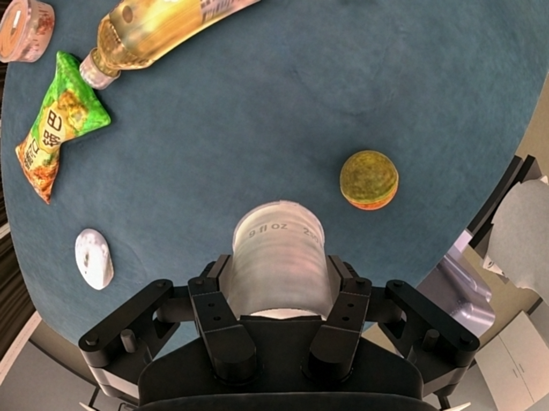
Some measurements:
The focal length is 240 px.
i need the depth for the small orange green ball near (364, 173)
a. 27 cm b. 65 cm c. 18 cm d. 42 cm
c
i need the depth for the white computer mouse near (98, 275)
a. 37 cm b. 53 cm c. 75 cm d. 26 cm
d
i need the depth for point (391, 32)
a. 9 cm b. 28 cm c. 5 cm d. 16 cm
d
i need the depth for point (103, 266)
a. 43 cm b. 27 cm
b
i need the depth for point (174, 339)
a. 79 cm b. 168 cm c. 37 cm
c
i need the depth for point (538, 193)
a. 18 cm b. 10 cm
a
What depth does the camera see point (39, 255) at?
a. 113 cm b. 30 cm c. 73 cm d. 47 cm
b
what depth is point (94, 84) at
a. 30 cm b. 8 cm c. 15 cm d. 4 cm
c
